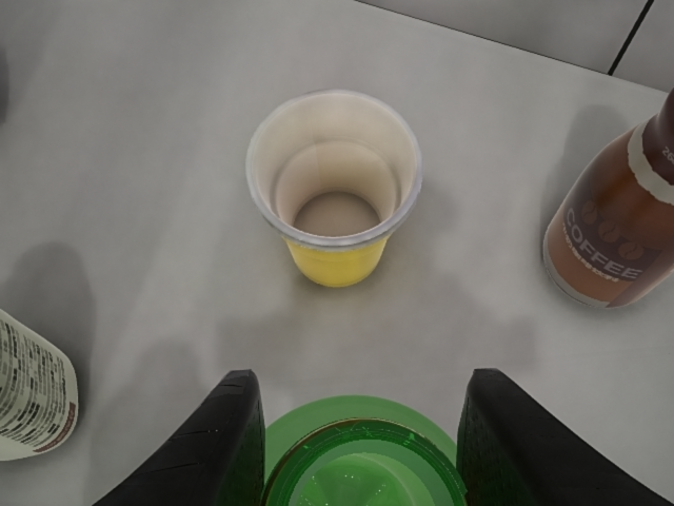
The z-distance from the camera to the nested yellow cup at (315, 142) is 33.6 cm.
Point (174, 160) appears at a camera distance of 40.1 cm.
Ranking point (535, 337) and point (165, 477) by depth, the farther comes out as point (535, 337).
The depth at point (202, 359) is 35.7 cm.
